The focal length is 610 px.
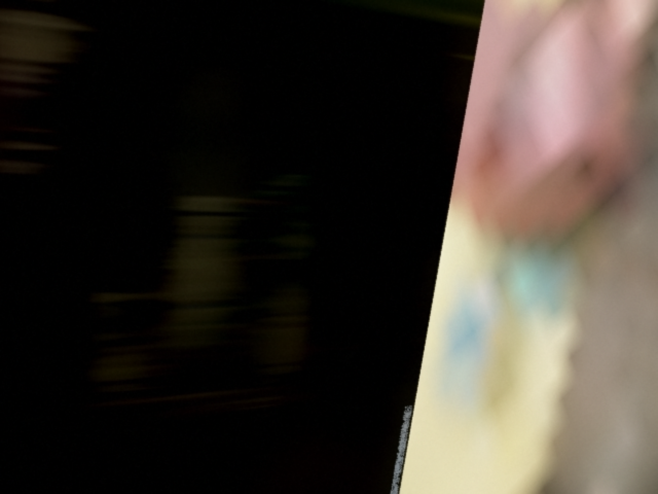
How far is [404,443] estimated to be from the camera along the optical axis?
1023 mm

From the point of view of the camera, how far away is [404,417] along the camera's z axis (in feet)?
3.299

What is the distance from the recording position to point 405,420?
3.309 feet
